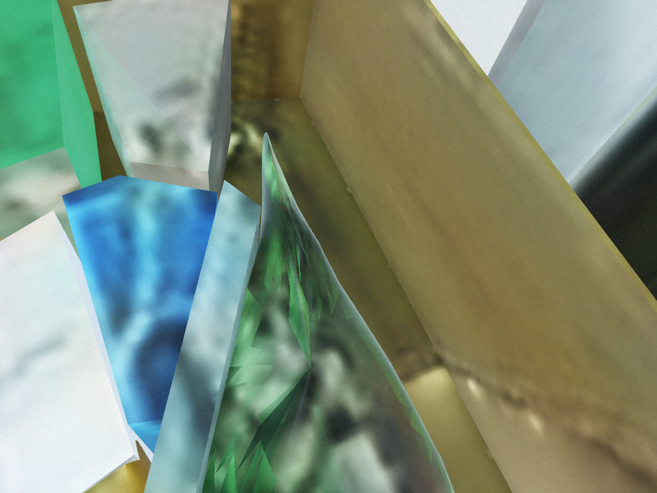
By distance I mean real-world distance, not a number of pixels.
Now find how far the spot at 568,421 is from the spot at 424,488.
As the crow flies, the spot at 424,488 to the spot at 568,421 is 6.5 cm.

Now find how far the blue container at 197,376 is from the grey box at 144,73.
As the crow flies, the grey box at 144,73 to the blue container at 197,376 is 13.9 cm.

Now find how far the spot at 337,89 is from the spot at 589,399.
As the crow flies, the spot at 589,399 to the spot at 337,89 is 18.6 cm.

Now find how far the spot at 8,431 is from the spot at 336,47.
As the crow flies, the spot at 336,47 to the spot at 8,431 is 21.7 cm.

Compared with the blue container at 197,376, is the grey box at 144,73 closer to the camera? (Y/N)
N

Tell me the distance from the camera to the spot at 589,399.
The camera's distance to the spot at 589,399 comes out to 18.4 cm.

